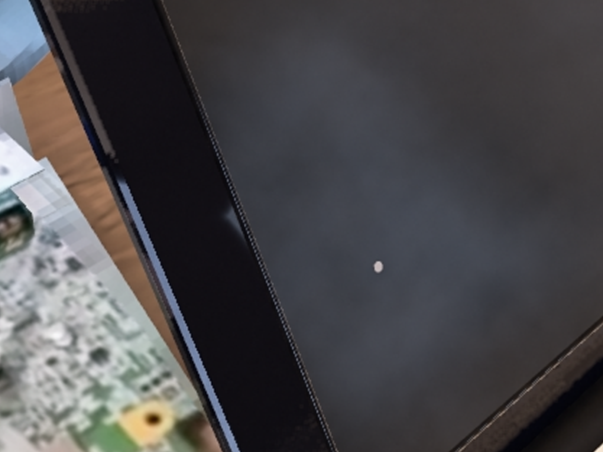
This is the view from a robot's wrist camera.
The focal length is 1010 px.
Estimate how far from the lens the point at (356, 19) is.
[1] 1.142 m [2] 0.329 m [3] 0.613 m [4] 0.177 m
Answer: [4] 0.177 m
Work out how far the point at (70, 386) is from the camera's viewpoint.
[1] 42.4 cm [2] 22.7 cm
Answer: [2] 22.7 cm
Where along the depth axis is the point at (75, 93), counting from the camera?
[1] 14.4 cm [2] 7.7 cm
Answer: [1] 14.4 cm
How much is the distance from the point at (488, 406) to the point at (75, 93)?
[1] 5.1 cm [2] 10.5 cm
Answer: [2] 10.5 cm
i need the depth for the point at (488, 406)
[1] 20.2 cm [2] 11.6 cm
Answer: [1] 20.2 cm
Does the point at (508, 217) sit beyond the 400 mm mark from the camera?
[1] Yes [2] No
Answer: [2] No
